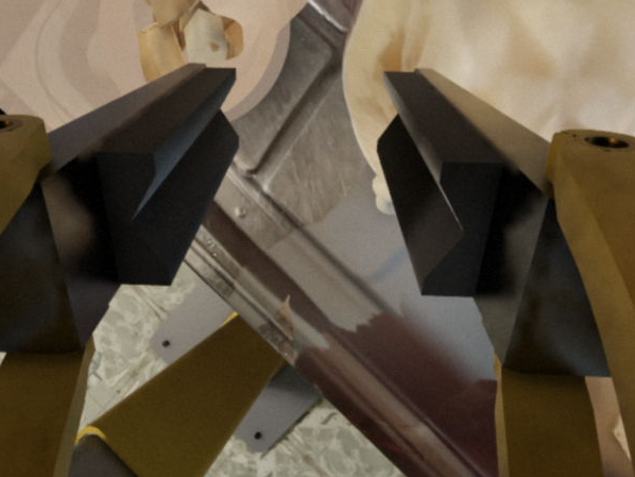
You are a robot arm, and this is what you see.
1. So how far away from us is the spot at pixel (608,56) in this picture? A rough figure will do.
approximately 8 inches
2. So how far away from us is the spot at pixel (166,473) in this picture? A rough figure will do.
approximately 25 inches
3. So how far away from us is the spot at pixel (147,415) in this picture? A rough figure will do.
approximately 27 inches
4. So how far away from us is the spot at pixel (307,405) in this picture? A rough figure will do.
approximately 52 inches
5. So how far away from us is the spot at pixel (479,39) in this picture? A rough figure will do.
approximately 8 inches
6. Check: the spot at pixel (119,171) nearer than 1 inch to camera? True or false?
false
